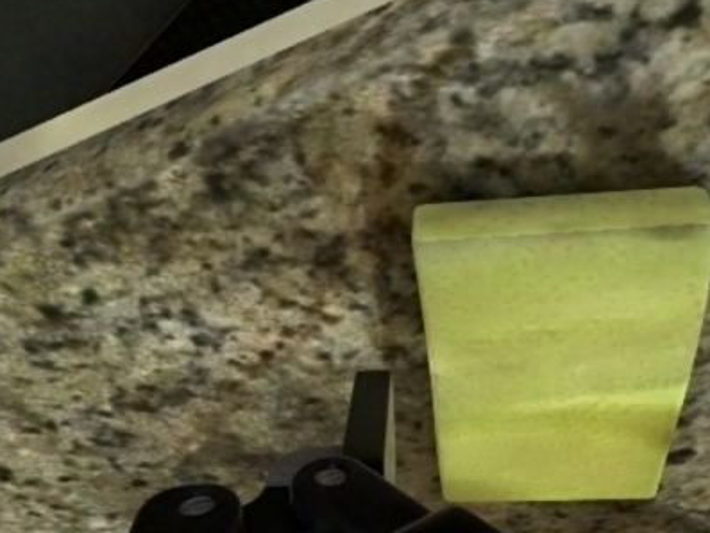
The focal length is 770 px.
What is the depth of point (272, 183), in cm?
17.6
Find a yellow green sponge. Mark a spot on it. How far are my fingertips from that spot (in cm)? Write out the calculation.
Where the fingertips would meet: at (591, 379), depth ≈ 17.2 cm
Yellow green sponge: at (580, 337), depth ≈ 18.6 cm
Forward = object depth - fingertip depth = 18.6 - 17.2 = 1.4 cm
Right of the fingertips ≈ 0.0 cm
Down from the fingertips ≈ -0.8 cm
Total distance = √(forward² + right² + down²) = √(1.4² + 0.0² + (-0.8)²) = 1.6 cm
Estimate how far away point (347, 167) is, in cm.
17.2
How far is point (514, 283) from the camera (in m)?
0.175
